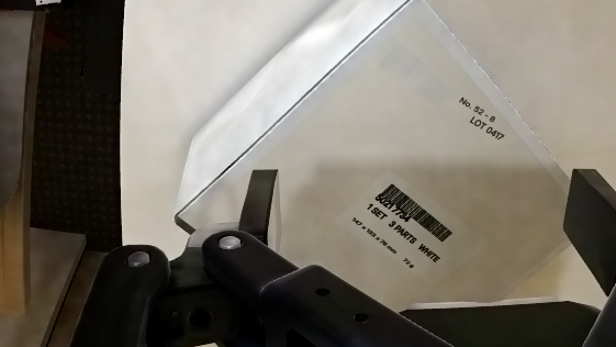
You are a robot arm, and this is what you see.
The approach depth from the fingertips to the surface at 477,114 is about 2 inches.
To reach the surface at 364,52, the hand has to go left.
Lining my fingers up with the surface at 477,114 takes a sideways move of 1 inch right.
